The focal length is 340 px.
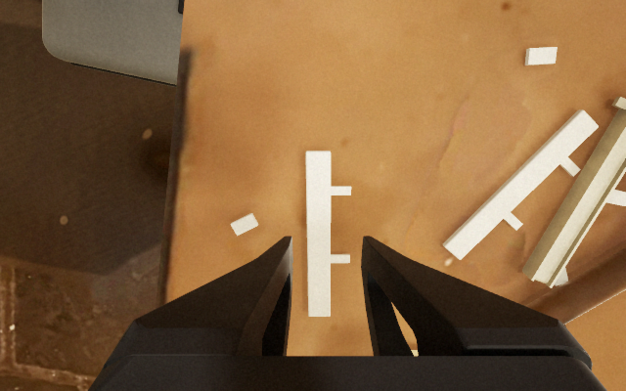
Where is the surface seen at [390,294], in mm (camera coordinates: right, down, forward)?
(20, 25, 87)

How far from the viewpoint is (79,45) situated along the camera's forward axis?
2.293ft

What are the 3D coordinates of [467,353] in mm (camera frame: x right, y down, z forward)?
(22, 23, 50)

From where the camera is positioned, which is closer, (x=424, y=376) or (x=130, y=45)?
(x=424, y=376)

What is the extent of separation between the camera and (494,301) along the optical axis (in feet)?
0.206

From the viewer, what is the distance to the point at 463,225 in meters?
0.166

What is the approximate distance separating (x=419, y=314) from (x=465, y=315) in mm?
12

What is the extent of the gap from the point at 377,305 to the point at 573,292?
11.9 cm

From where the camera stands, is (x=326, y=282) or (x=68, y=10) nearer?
(x=326, y=282)

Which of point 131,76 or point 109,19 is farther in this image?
point 131,76

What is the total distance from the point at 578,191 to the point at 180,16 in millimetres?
748

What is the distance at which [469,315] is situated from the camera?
0.057 meters

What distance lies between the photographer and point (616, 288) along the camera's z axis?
16.0cm

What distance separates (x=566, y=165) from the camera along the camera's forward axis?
0.158 m

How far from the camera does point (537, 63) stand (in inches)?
5.78

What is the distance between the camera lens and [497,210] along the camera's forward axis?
162mm

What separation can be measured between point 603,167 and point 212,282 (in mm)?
175
